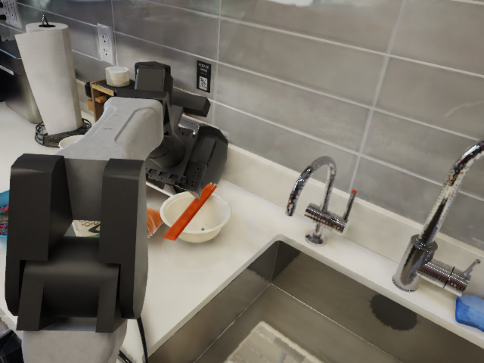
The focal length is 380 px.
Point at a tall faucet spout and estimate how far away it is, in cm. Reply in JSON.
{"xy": [460, 169], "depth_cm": 61.7}
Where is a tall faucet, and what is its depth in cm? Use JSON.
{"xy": [434, 272], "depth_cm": 70.2}
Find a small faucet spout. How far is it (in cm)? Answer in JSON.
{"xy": [324, 202], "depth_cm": 80.2}
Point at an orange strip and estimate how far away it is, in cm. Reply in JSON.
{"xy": [208, 191], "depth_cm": 88.3}
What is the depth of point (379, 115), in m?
0.740
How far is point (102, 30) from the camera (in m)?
1.142
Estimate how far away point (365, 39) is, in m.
0.701
